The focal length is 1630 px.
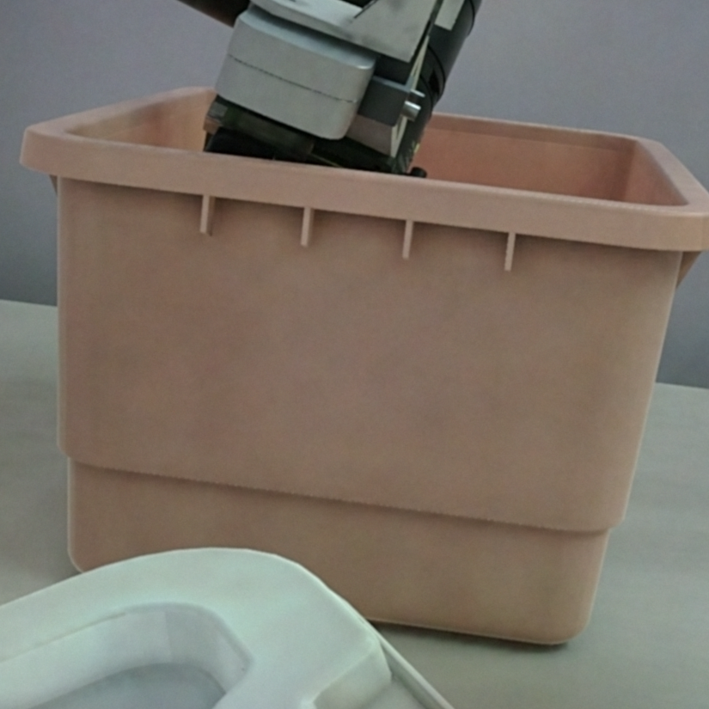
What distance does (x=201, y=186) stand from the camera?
471 millimetres

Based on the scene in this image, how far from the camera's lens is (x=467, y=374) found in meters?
0.490

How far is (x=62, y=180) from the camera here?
1.627ft

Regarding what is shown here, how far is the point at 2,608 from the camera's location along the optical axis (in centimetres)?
22.6

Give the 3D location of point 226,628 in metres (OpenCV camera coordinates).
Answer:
(-0.016, 0.035, 0.206)

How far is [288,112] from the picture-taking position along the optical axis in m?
0.464

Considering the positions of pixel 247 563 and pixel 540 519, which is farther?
pixel 540 519

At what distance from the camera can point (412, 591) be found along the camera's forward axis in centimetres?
51.4

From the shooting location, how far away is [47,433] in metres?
0.693

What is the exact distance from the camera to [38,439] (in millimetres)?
683

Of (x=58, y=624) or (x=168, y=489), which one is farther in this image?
(x=168, y=489)

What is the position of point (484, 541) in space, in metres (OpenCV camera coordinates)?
(0.040, 0.058, 0.507)

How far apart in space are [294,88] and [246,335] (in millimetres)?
79

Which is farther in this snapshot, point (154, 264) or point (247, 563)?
point (154, 264)

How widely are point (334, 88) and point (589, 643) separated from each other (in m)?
0.201

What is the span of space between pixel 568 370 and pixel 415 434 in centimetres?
5.0

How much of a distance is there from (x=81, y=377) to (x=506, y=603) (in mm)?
150
